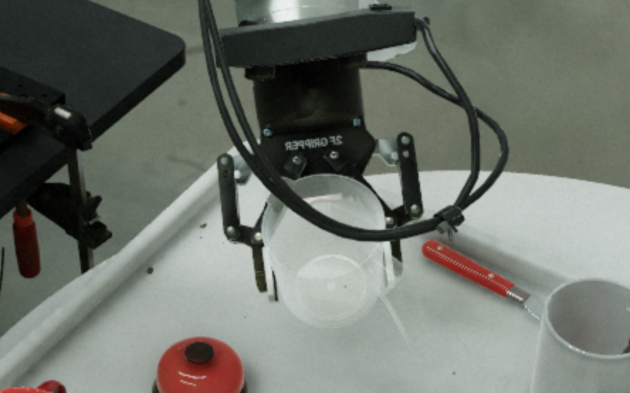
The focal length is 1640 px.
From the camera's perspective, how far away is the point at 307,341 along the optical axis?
128.0 centimetres

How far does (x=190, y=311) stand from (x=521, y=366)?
0.863ft

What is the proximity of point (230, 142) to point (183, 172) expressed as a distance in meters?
0.10

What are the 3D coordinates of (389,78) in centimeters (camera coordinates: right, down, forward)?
(12.6, -19.9, 278.1)

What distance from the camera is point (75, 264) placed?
2408 millimetres

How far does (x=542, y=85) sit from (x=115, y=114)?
4.853ft

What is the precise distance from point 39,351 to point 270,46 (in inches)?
13.33

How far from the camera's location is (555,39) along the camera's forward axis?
9.465 ft

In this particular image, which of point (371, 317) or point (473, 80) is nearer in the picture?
point (371, 317)

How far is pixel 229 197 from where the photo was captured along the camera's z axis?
1.12 metres

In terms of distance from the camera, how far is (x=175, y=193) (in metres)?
2.54

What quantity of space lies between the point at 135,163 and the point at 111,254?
0.699 ft

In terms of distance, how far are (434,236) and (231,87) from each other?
435 mm

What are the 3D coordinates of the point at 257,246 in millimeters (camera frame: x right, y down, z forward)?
(-39, 34, 1122)

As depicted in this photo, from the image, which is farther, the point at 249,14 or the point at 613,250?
the point at 613,250

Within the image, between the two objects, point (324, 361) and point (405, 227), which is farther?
point (324, 361)

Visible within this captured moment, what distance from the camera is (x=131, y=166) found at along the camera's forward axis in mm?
2583

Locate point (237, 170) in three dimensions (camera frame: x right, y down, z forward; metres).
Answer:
(-0.053, -0.017, 1.126)

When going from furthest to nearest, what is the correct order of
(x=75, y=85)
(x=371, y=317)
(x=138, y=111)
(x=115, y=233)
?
1. (x=138, y=111)
2. (x=115, y=233)
3. (x=75, y=85)
4. (x=371, y=317)

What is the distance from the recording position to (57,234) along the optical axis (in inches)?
96.73

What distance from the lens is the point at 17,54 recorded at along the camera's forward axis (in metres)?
1.46

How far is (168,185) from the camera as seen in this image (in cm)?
255.2

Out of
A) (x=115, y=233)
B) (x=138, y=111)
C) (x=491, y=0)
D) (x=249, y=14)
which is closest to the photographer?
(x=249, y=14)
